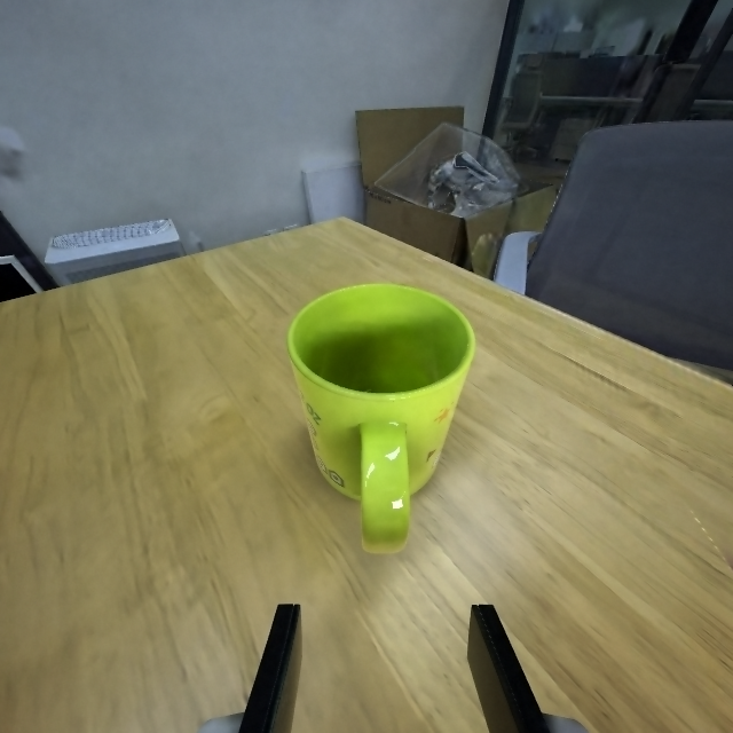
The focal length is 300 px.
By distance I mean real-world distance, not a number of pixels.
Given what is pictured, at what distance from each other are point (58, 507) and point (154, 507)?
5.6cm

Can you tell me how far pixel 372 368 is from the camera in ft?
0.684

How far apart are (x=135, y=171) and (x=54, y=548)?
4.385 feet

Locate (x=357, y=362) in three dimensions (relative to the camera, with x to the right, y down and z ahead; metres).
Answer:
(-0.006, -0.003, 0.202)

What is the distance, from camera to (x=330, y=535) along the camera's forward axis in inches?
6.34

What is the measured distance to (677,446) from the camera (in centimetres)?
19.9

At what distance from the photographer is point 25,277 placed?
2.670 feet

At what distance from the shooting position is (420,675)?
0.123 m

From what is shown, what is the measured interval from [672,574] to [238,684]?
8.20 inches

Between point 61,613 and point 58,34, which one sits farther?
point 58,34

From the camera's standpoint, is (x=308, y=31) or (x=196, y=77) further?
(x=308, y=31)

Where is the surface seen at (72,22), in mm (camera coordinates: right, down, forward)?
(-798, -935, 804)

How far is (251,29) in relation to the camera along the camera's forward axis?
1014 millimetres

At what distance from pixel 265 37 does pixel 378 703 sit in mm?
1635

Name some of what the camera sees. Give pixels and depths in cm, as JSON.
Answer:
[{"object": "lime-green mug", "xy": [381, 371], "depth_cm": 21.1}]

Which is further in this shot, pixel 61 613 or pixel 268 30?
pixel 268 30

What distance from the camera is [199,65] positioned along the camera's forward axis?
98.9 cm

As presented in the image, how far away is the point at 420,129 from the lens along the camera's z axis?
140.0cm
